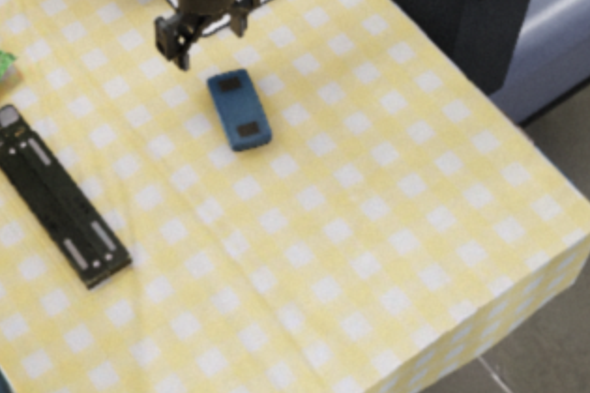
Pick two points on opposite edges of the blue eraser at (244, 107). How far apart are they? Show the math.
True span ≈ 5.7 cm
Endpoints: (217, 118), (260, 102)
Apparent span = √((260 - 217)² + (118 - 102)²) = 46 px
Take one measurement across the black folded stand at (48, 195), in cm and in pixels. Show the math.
True span ≈ 6.5 cm
Endpoints: (30, 210), (72, 178)
Apparent span = √((72 - 30)² + (210 - 178)²) = 53 px
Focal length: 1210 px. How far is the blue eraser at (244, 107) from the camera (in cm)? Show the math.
Distance = focal length · true span / apparent span = 1210 · 5.7 / 46 = 149.9 cm
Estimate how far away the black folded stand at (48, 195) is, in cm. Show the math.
Distance = focal length · true span / apparent span = 1210 · 6.5 / 53 = 148.4 cm
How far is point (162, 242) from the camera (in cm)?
144.0
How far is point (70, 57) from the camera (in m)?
1.590
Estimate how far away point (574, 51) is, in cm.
204.7
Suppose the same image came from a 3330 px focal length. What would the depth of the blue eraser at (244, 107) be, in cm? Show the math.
Distance = focal length · true span / apparent span = 3330 · 5.7 / 46 = 412.6 cm
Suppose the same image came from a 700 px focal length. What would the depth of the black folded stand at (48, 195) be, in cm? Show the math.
Distance = focal length · true span / apparent span = 700 · 6.5 / 53 = 85.8 cm
